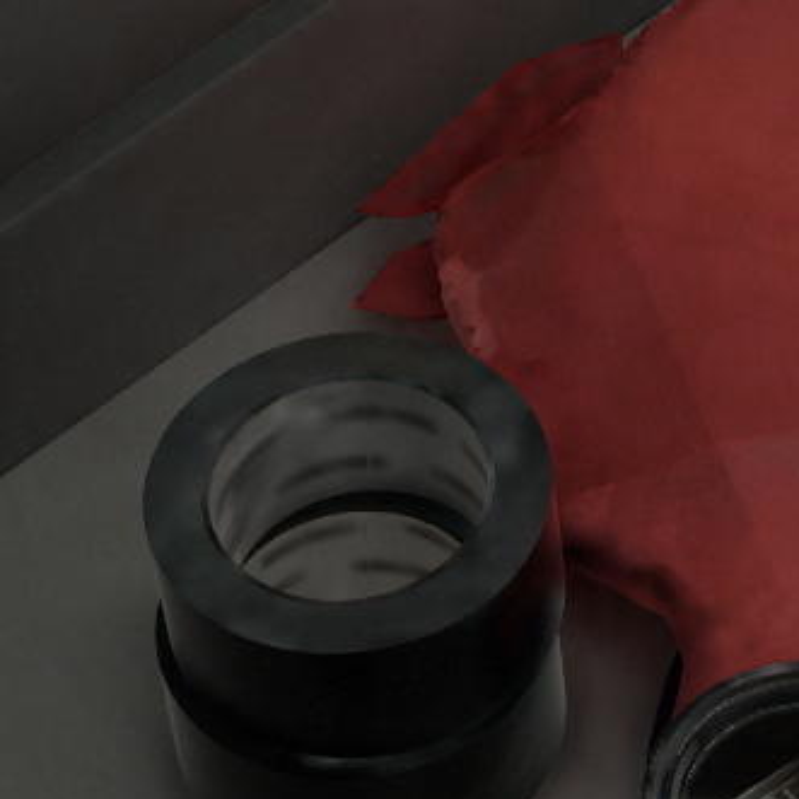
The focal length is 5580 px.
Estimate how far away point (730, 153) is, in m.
1.67
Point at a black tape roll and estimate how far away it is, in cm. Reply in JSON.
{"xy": [341, 797], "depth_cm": 156.0}
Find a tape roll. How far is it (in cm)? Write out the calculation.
Pixel: (394, 679)
Opposite edges: (316, 335), (399, 753)
Size in the image = √((399 − 316)² + (753 − 335)²) = 426 px
Actual size ≈ 12.3 cm
Distance from the camera = focal length × actual size ÷ size in the image = 5580 × 12.3 ÷ 426 = 161.1 cm
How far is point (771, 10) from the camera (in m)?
1.69
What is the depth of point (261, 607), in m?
1.52
